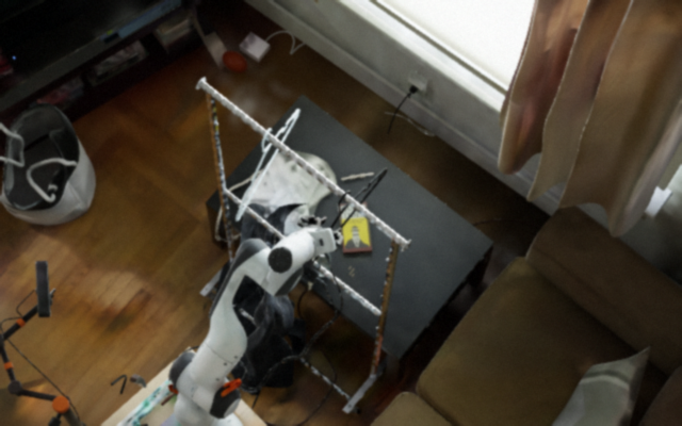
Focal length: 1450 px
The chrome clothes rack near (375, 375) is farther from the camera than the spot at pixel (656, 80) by 1.34 meters.
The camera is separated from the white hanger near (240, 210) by 4.22 meters.
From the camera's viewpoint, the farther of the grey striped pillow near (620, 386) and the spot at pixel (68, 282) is the spot at pixel (68, 282).
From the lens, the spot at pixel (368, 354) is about 5.59 meters away.
